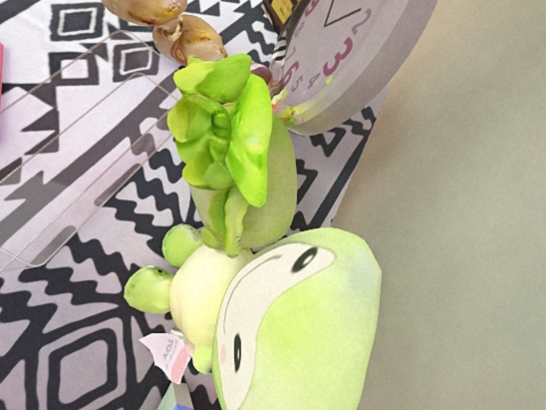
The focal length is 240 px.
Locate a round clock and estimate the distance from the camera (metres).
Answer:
(351,53), 0.216 metres

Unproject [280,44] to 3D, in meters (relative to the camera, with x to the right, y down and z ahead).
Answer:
(0.013, -0.243, 0.348)

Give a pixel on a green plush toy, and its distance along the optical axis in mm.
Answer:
(296, 389), 132 mm

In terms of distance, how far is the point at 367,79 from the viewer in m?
0.198

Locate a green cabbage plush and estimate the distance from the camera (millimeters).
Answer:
[255, 201], 174 millimeters

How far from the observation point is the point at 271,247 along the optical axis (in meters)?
0.220

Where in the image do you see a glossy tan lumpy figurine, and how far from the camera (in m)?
(157, 5), 0.255 m

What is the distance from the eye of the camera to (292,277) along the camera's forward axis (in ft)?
0.603

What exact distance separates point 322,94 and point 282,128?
0.055 meters

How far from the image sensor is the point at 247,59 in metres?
0.180

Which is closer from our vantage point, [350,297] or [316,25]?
[350,297]

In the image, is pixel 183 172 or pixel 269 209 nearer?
pixel 183 172

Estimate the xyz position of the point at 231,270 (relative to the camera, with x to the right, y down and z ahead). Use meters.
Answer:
(-0.038, 0.063, 0.233)

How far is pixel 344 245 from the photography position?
0.210 meters

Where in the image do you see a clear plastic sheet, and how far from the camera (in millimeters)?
[123,90], 322 millimeters

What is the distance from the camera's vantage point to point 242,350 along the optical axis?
0.507 ft

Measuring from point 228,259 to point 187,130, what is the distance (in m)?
0.130

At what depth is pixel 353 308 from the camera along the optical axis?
0.535 feet

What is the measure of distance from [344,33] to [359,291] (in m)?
0.250

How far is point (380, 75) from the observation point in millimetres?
197

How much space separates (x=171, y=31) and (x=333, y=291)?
0.354 meters
